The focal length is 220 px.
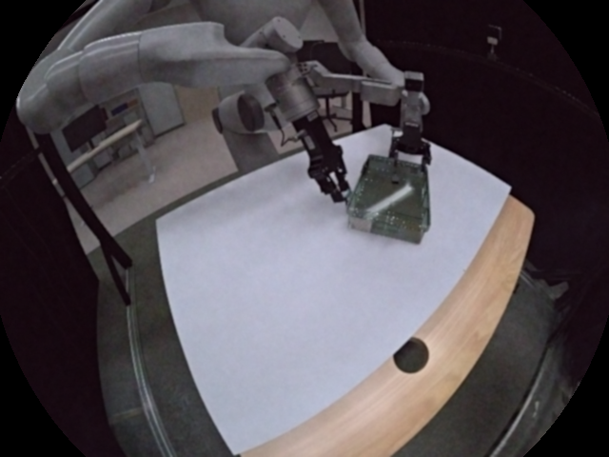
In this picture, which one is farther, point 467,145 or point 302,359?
point 467,145

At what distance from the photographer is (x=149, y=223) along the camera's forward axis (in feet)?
5.16

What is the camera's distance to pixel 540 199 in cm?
75.4

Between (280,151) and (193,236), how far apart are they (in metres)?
1.97

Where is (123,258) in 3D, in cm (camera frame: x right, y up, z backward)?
(-122.9, -20.3, -111.0)

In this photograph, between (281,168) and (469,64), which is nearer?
(281,168)

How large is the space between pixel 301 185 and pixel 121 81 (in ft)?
1.28

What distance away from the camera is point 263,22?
0.924 feet

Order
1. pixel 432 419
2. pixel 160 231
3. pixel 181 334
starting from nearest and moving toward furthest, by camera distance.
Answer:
pixel 181 334 < pixel 160 231 < pixel 432 419

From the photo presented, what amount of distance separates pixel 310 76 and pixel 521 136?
137.0 cm

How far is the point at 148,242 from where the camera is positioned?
1402 mm

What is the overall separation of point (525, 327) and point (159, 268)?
2.25 m

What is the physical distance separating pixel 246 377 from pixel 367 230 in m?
0.28

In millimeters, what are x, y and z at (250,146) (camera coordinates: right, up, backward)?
(-186, 285, -703)

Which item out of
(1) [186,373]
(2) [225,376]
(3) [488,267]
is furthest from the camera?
(1) [186,373]

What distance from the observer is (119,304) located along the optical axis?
1.01 m

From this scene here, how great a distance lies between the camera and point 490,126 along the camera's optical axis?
34.27 inches

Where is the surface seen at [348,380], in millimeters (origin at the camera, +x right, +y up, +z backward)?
(49, -168, -198)

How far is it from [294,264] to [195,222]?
0.24 meters

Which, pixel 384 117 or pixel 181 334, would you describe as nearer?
pixel 181 334

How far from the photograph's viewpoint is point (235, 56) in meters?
0.18

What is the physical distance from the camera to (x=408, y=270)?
11.41 inches

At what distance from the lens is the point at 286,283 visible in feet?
0.98
